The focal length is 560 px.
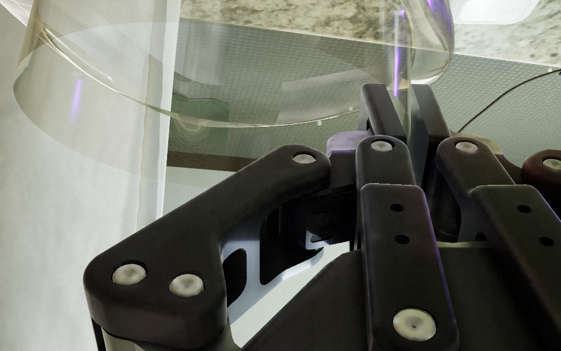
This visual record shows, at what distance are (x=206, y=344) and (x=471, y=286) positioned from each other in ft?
0.144

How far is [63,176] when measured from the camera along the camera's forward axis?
21.9 centimetres

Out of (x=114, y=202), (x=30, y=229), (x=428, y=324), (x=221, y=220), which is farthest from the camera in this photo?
(x=114, y=202)

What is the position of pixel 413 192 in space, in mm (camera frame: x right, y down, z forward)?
(24, 3, 103)

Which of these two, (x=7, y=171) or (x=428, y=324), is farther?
(x=7, y=171)

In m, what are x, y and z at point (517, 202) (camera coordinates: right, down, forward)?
(0.043, 0.005, 0.101)

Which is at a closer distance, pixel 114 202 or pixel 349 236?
pixel 349 236

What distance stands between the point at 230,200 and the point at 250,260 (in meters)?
0.013

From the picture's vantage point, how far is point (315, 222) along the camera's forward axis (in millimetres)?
125

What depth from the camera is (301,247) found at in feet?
0.423

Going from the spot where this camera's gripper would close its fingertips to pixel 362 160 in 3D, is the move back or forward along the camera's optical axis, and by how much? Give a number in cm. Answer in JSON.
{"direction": "back", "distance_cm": 5.1}

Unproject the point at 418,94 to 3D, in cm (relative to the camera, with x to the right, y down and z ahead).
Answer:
(3.9, -2.3, 15.8)

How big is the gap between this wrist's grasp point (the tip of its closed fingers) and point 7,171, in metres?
0.140

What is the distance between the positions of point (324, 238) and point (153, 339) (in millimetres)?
52

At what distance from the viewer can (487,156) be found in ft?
0.403

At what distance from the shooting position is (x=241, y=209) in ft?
0.347

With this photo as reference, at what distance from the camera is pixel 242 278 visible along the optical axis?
0.115 metres

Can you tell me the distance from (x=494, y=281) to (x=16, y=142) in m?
0.183

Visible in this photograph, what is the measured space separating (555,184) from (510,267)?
3.5 cm

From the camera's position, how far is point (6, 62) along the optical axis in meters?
0.219

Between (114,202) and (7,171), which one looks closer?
(7,171)

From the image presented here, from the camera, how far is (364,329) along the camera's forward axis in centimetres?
8.4

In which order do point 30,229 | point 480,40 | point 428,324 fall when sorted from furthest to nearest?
point 480,40, point 30,229, point 428,324

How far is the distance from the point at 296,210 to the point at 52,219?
127 mm

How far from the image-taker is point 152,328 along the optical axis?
0.285ft

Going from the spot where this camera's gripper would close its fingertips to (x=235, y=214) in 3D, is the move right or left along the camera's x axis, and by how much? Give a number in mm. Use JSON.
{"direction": "left", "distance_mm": 41}

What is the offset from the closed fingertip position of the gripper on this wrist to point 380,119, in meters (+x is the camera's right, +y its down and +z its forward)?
(-0.007, 0.004, -0.028)
